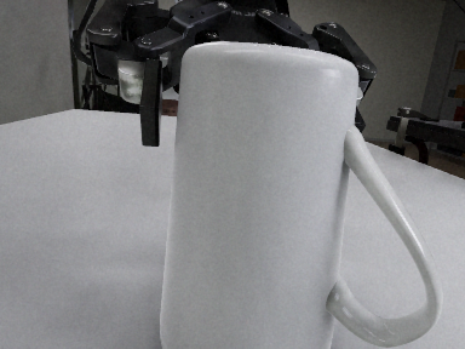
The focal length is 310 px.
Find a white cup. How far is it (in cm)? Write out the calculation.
Location: (233, 282)
Opposite edges: (171, 195), (398, 195)
Size in the image = 398 - 171 = 227 px
Physical size: about 8.4 cm
Depth = focal length * physical size / size in the image = 310 * 8.4 / 227 = 11.5 cm
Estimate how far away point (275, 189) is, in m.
0.102
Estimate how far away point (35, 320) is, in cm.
14.8
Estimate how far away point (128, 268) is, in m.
0.195
